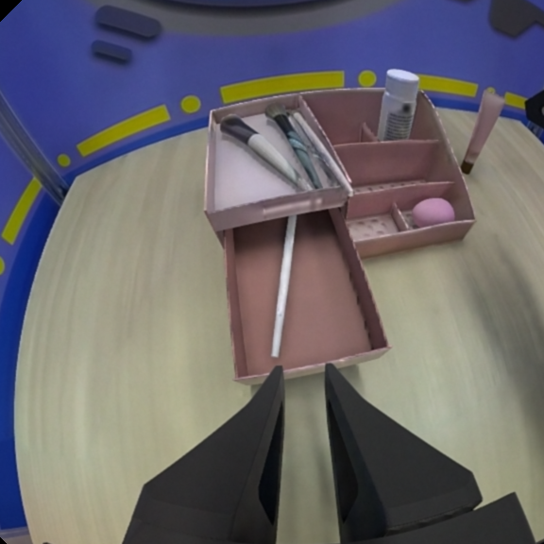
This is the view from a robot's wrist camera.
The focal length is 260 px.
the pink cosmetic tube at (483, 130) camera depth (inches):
9
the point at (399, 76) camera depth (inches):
8
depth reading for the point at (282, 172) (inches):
8
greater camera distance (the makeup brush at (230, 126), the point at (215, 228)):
makeup brush at (230, 126)
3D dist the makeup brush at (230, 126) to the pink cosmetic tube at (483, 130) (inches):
13
